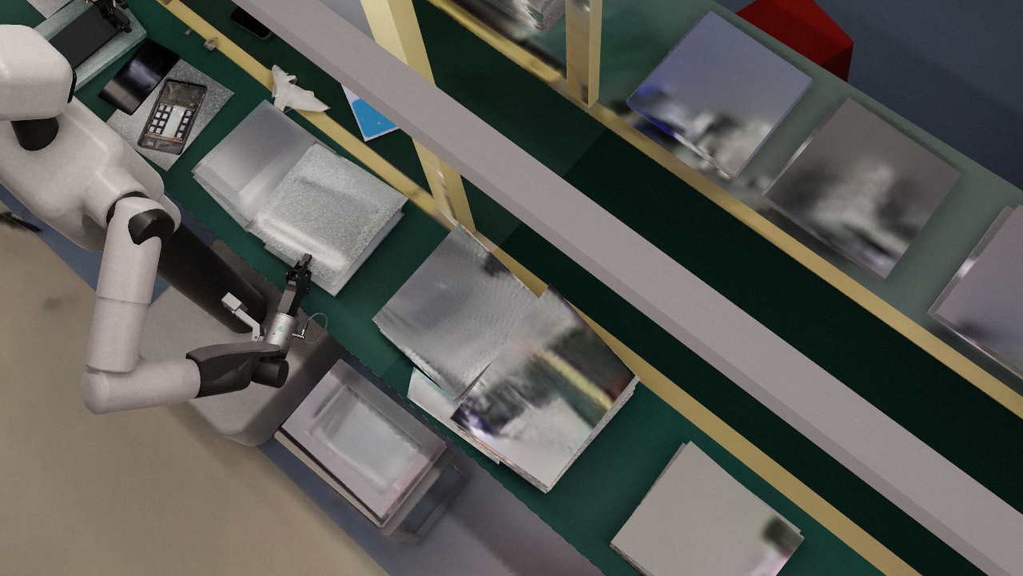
what length is the black screen panel near (122, 97)
Use m.
0.19
Find the true width of the shallow rectangular bin near (356, 437). Use m.
0.25
Compute the depth of the black screen panel near (122, 97) in camera coordinates. Use m.
2.12
If you measured the shallow rectangular bin near (356, 437) with a tape, what would you get along its longest side (m)?
0.36
